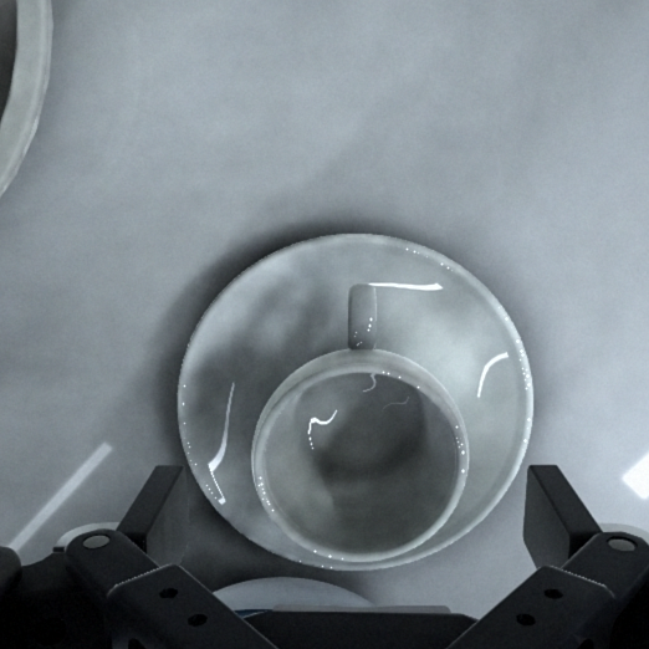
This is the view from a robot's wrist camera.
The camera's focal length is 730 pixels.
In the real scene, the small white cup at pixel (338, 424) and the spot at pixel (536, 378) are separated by 74 mm, point to point.
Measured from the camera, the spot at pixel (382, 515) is 236 mm away.
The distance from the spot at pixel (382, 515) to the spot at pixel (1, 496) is 148 mm.
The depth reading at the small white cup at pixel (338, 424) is 257 mm.
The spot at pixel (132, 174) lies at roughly 251 mm from the camera.
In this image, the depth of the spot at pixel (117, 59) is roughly 243 mm.
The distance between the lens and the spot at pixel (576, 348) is 259 mm.
